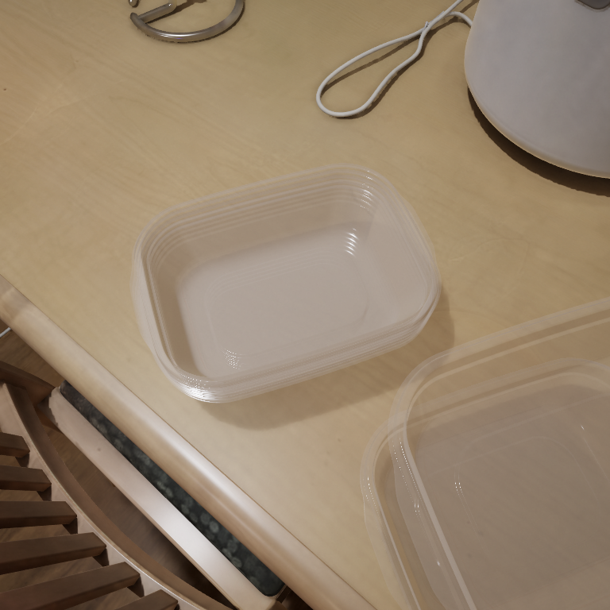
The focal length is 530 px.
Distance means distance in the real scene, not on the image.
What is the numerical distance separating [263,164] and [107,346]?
0.743ft

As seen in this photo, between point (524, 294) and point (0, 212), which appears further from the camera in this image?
point (0, 212)

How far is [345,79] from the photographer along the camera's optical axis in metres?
0.569

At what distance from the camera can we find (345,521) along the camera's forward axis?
14.42 inches

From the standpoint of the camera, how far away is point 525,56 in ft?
1.414

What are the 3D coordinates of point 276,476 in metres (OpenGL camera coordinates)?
(-0.020, -0.124, -0.380)

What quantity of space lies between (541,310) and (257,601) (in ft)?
1.499

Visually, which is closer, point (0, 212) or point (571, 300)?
point (571, 300)

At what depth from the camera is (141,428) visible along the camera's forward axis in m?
0.397

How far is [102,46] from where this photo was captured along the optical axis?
59.2 cm

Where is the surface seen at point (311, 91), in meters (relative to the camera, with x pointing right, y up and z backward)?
(0.007, 0.227, -0.561)

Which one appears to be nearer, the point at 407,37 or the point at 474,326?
the point at 474,326

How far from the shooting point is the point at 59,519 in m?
0.532

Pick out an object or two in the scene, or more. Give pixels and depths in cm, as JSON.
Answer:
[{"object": "rice cooker power cord", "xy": [341, 113], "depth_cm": 53.7}, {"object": "clear lunchbox", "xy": [326, 287], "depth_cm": 41.9}, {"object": "metal wire stand", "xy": [171, 7], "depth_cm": 61.1}]

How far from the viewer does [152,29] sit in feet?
1.939

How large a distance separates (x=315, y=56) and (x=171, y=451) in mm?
446

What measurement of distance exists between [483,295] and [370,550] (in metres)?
0.224

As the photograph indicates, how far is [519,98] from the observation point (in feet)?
1.499
